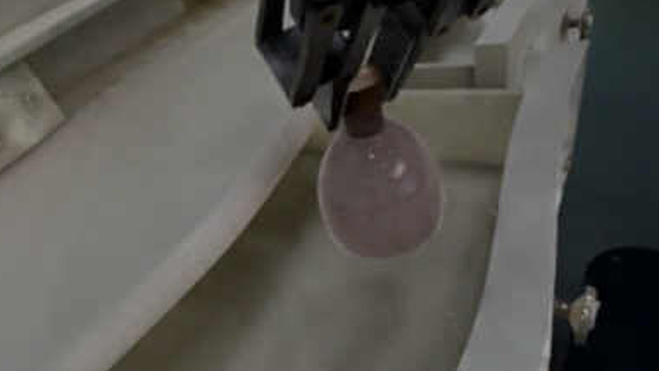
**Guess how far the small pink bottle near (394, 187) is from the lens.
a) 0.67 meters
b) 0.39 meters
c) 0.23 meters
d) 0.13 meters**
c) 0.23 meters

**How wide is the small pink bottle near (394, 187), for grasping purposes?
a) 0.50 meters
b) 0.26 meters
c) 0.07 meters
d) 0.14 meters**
c) 0.07 meters

